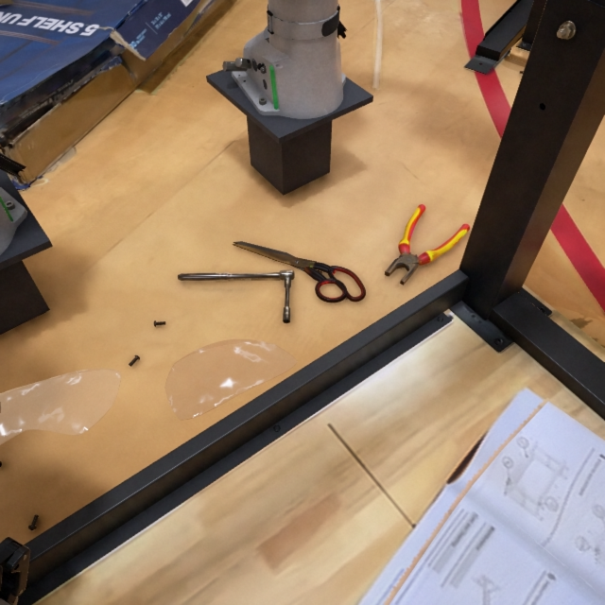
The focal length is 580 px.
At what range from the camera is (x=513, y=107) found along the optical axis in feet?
2.236

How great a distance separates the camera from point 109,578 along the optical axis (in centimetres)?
69.2

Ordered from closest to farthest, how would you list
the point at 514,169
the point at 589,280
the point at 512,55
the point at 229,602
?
1. the point at 229,602
2. the point at 514,169
3. the point at 589,280
4. the point at 512,55

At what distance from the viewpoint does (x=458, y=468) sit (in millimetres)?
776

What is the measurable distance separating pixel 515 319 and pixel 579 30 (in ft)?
1.437

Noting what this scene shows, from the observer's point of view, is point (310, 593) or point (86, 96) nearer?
point (310, 593)

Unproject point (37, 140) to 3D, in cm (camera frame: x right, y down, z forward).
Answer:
(-53.6, -32.8, 116.8)

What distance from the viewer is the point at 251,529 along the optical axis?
0.727m

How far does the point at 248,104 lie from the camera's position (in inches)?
40.09

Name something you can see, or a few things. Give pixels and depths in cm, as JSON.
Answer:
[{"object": "long white strip", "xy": [379, 26], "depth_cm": 156.5}, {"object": "clear plastic sheet", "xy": [54, 402], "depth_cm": 86.6}, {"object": "silver socket wrench", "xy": [285, 319], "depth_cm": 97.0}]

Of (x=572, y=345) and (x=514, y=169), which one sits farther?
(x=572, y=345)

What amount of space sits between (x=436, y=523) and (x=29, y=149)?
1018 millimetres

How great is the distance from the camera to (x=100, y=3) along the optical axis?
1.341 metres

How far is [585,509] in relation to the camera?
2.421ft

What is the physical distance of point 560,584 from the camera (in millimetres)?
686

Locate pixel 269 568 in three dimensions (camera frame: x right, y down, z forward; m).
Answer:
(-0.039, 0.322, 0.699)

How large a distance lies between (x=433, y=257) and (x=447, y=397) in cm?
29.5

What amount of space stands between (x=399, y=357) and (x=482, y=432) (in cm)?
16.1
